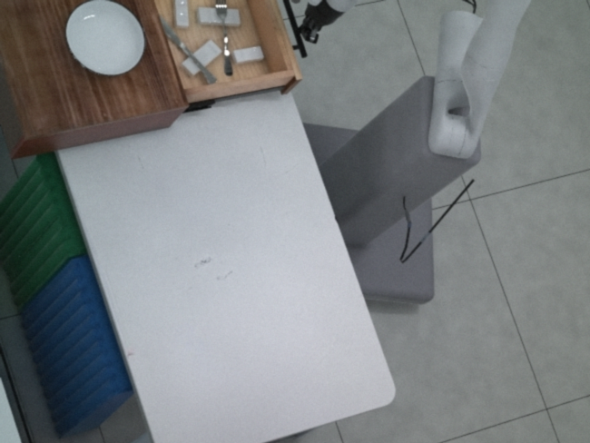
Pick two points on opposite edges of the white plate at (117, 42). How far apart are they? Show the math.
True span: about 17.0 cm
Edge pixels: (66, 37), (145, 37)
Apparent span = 145 - 66 = 79 px
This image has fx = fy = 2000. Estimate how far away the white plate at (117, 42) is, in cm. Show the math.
Depth = focal length * true span / apparent span = 2000 * 17.0 / 79 = 430.4 cm
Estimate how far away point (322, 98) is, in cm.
524.9
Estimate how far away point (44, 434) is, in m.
4.688
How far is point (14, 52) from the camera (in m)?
4.217
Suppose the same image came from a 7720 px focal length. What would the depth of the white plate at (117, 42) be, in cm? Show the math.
Depth = focal length * true span / apparent span = 7720 * 17.0 / 79 = 1661.3 cm
